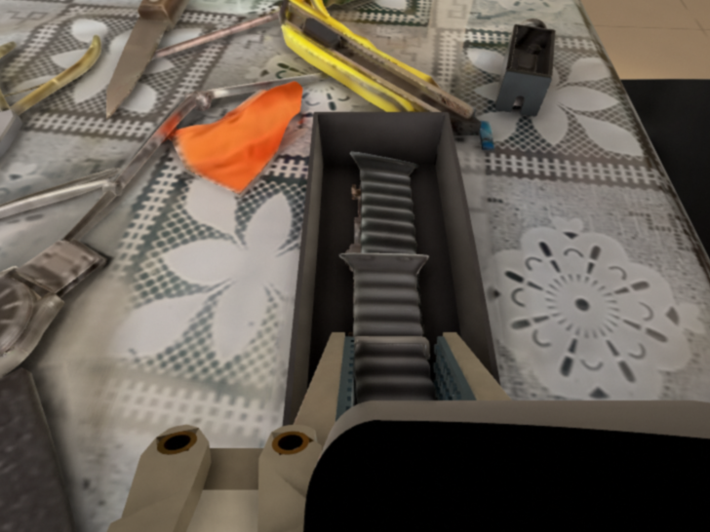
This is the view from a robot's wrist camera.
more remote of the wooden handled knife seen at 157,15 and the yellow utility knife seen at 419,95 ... The wooden handled knife
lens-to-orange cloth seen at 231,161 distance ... 21.0 cm
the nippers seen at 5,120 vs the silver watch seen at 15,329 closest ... The silver watch
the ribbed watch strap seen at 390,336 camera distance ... 13.4 cm
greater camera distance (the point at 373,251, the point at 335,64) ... The point at 335,64
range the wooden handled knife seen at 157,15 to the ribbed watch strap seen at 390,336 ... 28.1 cm
